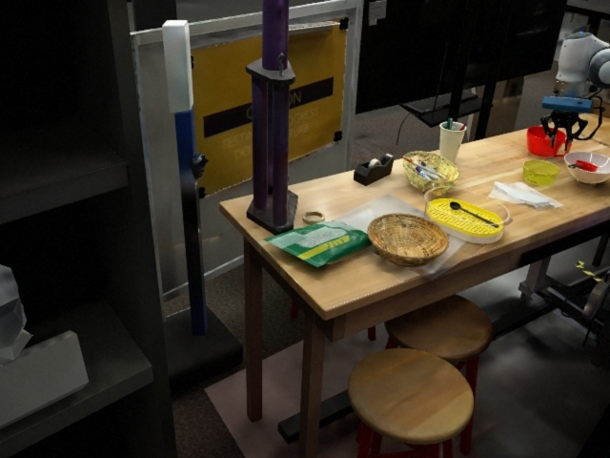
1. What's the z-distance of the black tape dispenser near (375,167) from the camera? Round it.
around 196 cm
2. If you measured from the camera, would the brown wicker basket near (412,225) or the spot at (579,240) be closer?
the brown wicker basket near (412,225)
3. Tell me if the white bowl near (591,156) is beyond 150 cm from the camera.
yes
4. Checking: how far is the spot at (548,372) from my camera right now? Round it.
around 258 cm
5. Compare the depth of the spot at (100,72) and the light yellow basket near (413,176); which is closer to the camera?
the spot at (100,72)
